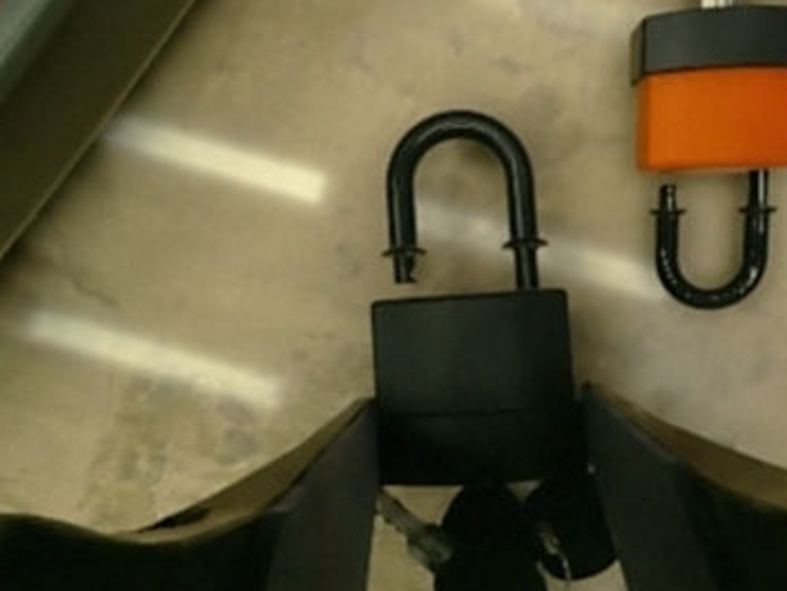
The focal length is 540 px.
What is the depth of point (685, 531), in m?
0.081
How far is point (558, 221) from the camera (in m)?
0.171
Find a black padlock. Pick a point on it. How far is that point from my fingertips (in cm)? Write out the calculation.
Where the fingertips would meet: pixel (474, 389), depth ≈ 14.0 cm
Black padlock: pixel (438, 400), depth ≈ 13.6 cm
Ahead = object depth − fingertip depth = 13.6 − 14.0 = -0.4 cm
Right of the fingertips ≈ -0.9 cm
Down from the fingertips ≈ 0.3 cm
Straight-line distance = √(ahead² + right² + down²) = √((-0.4)² + (-0.9)² + 0.3²) = 1.0 cm
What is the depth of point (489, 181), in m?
0.172
